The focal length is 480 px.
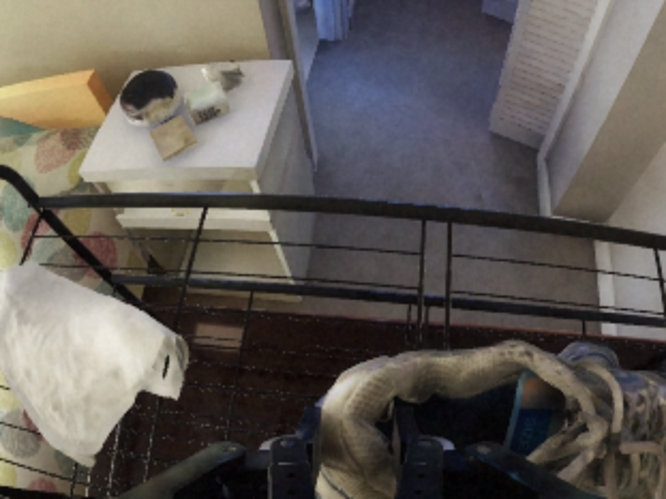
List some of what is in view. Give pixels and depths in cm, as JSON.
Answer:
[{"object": "black metal shoe rack", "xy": [322, 204], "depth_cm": 39.0}, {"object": "white cloth", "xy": [71, 380], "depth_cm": 31.2}]

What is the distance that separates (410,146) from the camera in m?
1.832

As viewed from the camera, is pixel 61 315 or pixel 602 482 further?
pixel 61 315

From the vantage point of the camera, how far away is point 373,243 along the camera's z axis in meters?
1.632

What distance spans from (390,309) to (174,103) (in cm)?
89.7

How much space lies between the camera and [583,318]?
499 mm

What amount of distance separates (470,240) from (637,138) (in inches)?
26.51

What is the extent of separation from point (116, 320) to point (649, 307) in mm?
1330

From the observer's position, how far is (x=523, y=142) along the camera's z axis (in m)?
1.786

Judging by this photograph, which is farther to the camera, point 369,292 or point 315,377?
point 315,377

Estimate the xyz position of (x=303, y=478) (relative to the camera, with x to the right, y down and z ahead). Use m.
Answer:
(-0.008, 0.059, 0.113)

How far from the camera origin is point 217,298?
5.181ft

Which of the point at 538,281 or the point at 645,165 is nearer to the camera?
the point at 645,165

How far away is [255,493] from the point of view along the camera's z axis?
13.6 cm

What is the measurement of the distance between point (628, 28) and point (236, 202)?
43.91 inches

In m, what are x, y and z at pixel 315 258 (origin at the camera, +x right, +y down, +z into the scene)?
(-0.058, 0.029, 1.621)

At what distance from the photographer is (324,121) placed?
1.933 metres

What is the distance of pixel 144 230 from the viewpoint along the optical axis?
1.311 meters
